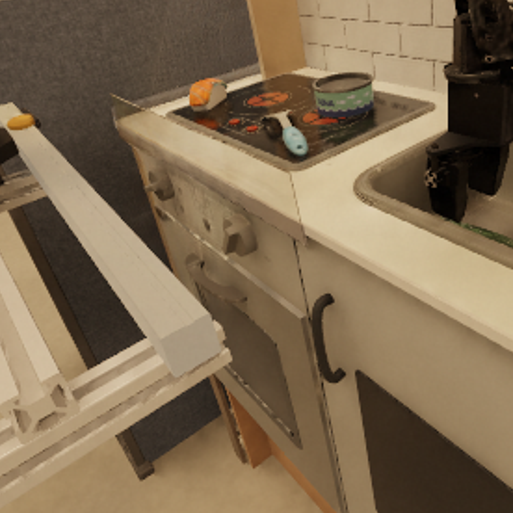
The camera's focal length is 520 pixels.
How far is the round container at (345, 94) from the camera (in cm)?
54.6
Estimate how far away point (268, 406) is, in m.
0.67
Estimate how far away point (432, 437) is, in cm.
37.1
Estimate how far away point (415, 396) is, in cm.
37.1
